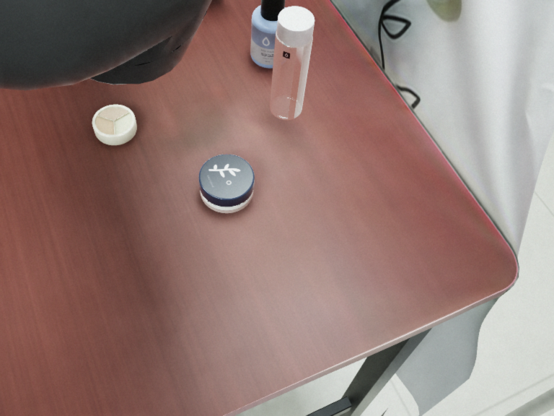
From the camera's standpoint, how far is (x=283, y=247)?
1.910 feet

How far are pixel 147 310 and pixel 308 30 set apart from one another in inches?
11.79

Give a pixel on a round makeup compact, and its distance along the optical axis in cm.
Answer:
[117,125], 62.6 cm

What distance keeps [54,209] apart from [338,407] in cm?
67.1

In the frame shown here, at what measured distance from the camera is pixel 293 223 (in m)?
0.60

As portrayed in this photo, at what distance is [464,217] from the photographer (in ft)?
2.01

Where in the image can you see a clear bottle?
(283,75)

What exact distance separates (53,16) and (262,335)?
0.38 metres

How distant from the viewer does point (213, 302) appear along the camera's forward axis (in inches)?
21.55

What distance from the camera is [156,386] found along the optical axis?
1.656 feet

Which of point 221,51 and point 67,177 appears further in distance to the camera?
point 221,51

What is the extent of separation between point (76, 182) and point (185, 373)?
0.23 metres

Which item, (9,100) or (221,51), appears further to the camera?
(221,51)

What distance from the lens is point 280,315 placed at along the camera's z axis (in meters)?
0.55

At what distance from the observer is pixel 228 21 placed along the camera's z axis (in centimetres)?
74.3

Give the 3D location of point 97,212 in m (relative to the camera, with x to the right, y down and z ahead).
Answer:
(-0.177, 0.005, 0.589)

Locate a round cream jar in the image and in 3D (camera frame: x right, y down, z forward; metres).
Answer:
(220, 209), at (-0.056, 0.002, 0.592)

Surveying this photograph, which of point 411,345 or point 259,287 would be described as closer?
point 259,287

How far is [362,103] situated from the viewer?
27.02 inches

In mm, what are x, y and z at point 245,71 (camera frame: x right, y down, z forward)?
(-37, -160, 700)
